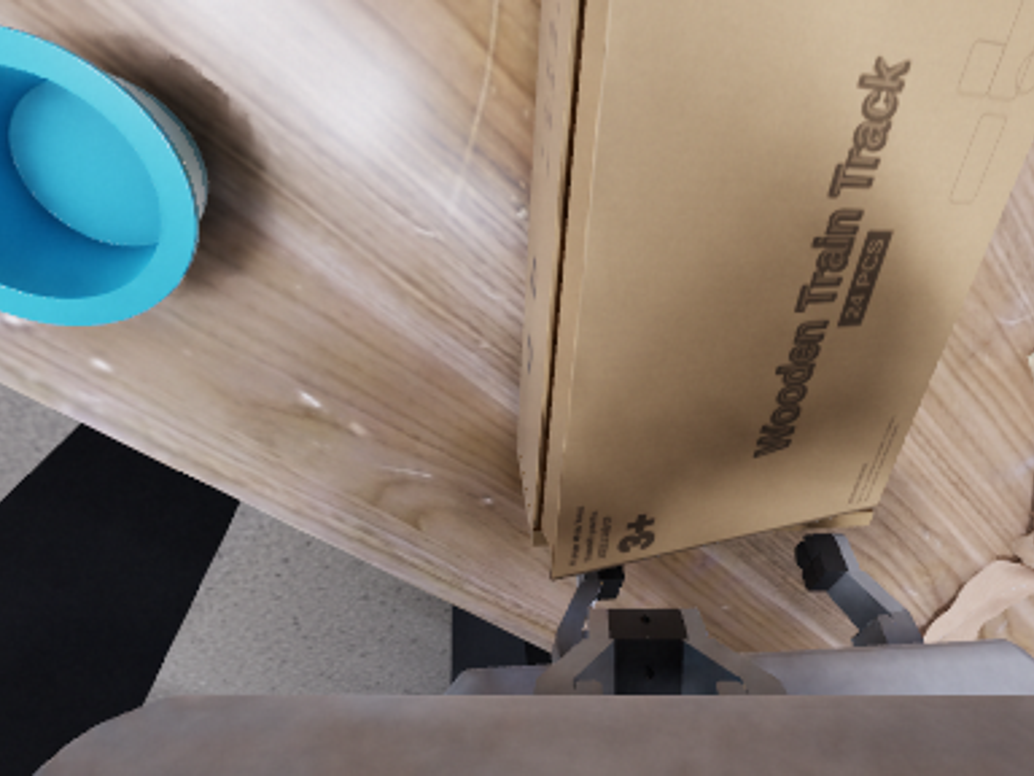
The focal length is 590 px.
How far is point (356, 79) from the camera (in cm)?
19.0
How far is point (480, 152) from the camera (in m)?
0.207
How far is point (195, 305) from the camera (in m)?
0.214
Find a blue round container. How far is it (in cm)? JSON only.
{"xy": [33, 125], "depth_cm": 17.8}
